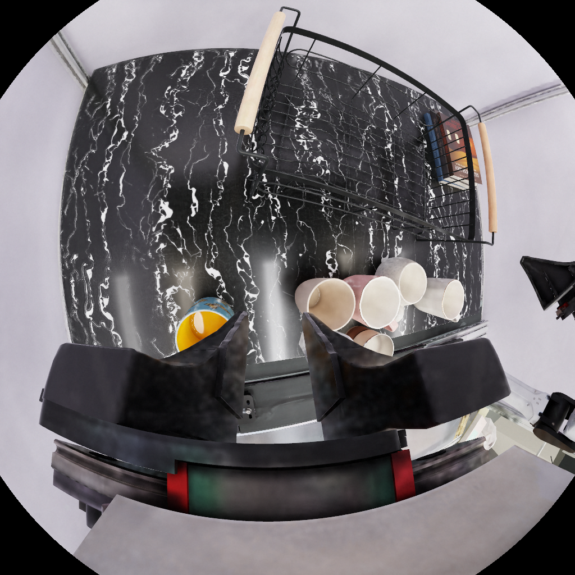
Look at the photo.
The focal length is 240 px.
In camera coordinates, the black wire dish rack @ 251,107 has a depth of 19 cm.
Of the cream cup @ 437,295 and the spot at 162,395, the shallower in depth is the spot at 162,395.
The camera's distance to the spot at 498,404 comes out to 54 cm.
The camera sees the spot at 355,324 at a depth of 47 cm.
The spot at 387,96 lies at roughly 44 cm from the camera.
Looking through the camera, the spot at 49,258 is about 31 cm away.
The straight-line distance between the cream cup @ 437,295 and the black wire dish rack @ 251,107 is 44 cm.
The depth of the spot at 215,208 is 38 cm.
